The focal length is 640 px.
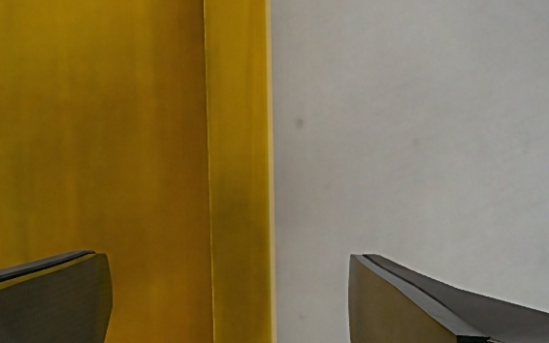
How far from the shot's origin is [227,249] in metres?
0.134

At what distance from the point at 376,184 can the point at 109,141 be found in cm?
8.3

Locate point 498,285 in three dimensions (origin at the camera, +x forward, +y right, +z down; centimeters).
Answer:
(20.2, 7.1, 3.6)

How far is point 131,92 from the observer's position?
0.191 metres

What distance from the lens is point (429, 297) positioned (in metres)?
0.071

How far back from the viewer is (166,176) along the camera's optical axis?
0.195m

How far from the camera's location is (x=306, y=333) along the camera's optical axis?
205 millimetres

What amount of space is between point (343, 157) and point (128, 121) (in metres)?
0.067

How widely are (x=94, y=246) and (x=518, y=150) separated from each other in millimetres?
135

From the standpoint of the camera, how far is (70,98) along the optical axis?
192 mm

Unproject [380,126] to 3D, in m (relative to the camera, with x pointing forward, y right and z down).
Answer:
(0.196, 0.033, -0.014)

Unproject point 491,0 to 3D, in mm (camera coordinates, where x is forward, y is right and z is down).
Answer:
(191, 66, -52)

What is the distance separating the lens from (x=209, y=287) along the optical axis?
0.654 feet

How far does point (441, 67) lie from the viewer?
19.4 cm

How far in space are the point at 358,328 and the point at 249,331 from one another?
3.4 centimetres

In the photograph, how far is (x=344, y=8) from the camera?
0.191 metres
